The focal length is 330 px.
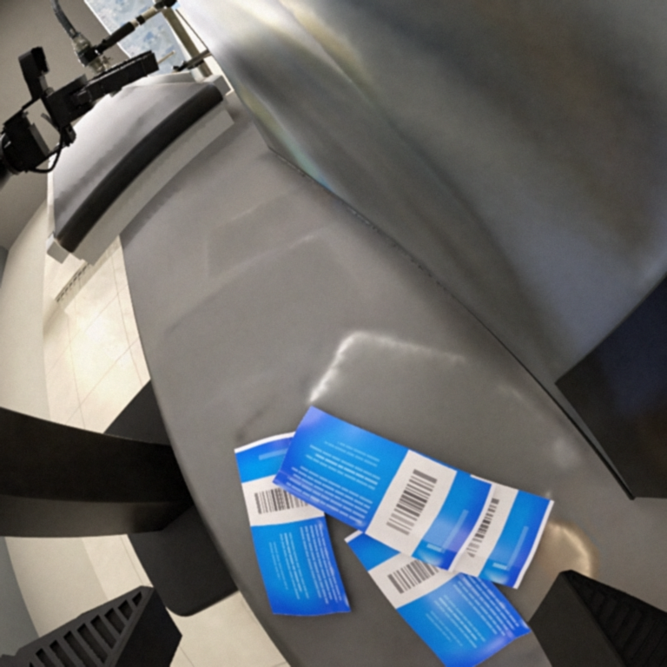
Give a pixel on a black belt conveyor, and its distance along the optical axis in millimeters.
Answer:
(165,140), 342 millimeters

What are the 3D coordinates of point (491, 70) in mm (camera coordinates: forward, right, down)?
(62, 43, -71)

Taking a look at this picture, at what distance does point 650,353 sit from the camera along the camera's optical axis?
6.9 centimetres

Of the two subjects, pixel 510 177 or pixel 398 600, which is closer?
pixel 510 177

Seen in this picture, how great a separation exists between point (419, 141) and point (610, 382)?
12.6 centimetres

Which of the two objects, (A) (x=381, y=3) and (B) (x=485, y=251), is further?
(B) (x=485, y=251)

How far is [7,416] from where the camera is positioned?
306 mm

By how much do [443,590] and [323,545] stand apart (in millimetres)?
79

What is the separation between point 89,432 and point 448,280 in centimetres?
61.8

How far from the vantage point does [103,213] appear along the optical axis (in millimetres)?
344

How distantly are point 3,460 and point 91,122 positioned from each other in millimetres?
839

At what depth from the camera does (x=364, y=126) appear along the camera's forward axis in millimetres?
141

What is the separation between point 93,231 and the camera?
35.4 cm

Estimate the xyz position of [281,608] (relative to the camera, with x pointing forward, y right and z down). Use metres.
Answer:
(0.162, -0.034, 0.182)

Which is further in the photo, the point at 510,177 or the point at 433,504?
the point at 433,504

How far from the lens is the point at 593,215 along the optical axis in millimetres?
69

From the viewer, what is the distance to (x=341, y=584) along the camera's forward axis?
0.159 meters

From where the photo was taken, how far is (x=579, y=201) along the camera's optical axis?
7.0 centimetres
